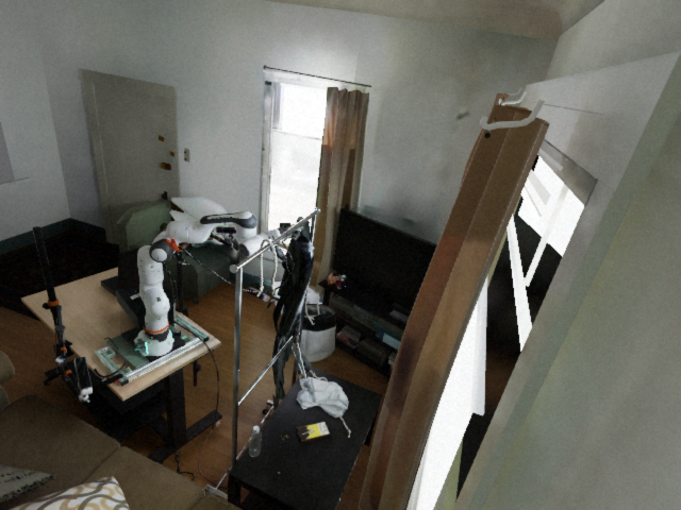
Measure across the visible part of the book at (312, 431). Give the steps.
Actual span ≈ 17.0 cm
Edges: (299, 435), (327, 428)
Span in the image = √((327 − 299)² + (435 − 428)²) = 29 px
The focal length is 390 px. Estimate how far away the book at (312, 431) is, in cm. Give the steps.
Distance = focal length × actual span ÷ span in the image = 390 × 17.0 ÷ 29 = 228.6 cm
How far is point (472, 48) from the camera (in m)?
2.817
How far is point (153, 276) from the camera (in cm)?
194.8
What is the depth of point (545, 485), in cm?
69.3
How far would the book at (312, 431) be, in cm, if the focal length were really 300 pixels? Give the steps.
Distance = focal length × actual span ÷ span in the image = 300 × 17.0 ÷ 29 = 175.9 cm
